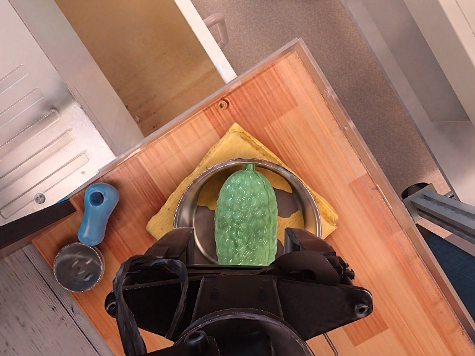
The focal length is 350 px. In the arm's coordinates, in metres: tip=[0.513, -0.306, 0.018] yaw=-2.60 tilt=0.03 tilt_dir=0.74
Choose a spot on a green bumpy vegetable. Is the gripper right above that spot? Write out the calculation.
Green bumpy vegetable: at (258, 207)
Where the gripper would land: (239, 234)
Gap right in the picture ≈ 0.011 m
Gap up in the picture ≈ 0.017 m
Picture right, in the arm's axes = (cos(yaw), sin(yaw)) = (cos(-2.60), sin(-2.60)) = (-0.857, -0.516)
Picture up, in the arm's axes = (-sin(yaw), cos(yaw)) = (0.516, -0.857)
Move = gap right * picture right + gap up * picture up = 0.011 * (-0.857, -0.516) + 0.017 * (0.516, -0.857) = (-0.001, -0.020) m
Goal = tip + move = (0.513, -0.306) + (-0.001, -0.020) = (0.512, -0.326) m
Length of the move = sqrt((-0.001)^2 + (-0.020)^2) = 0.02002 m
Lined up (within 0.02 m)? 0.02002 >= 0.02, so no
